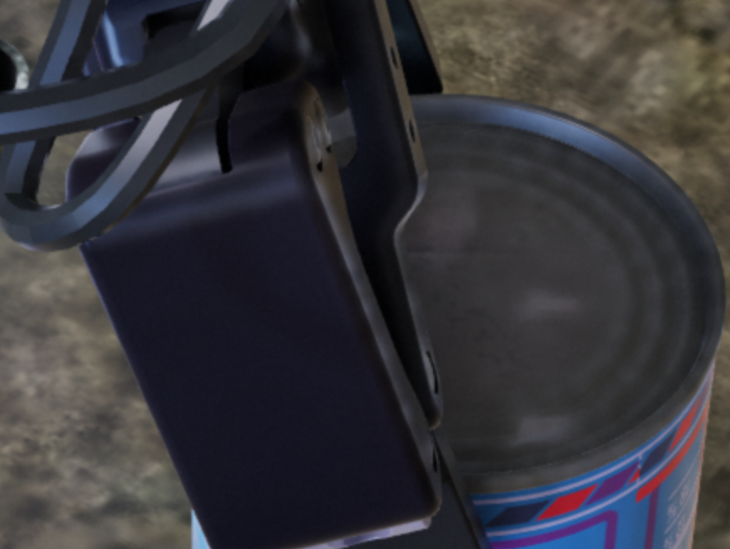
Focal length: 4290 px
[INFO] the spot at (x=509, y=345) or the spot at (x=267, y=140) farther away: spot at (x=509, y=345)
[INFO] lens-to-spot at (x=450, y=457) distance (centimeters): 54
[INFO] nearer to lens (the spot at (x=370, y=314) / the spot at (x=568, y=207)): spot at (x=370, y=314)
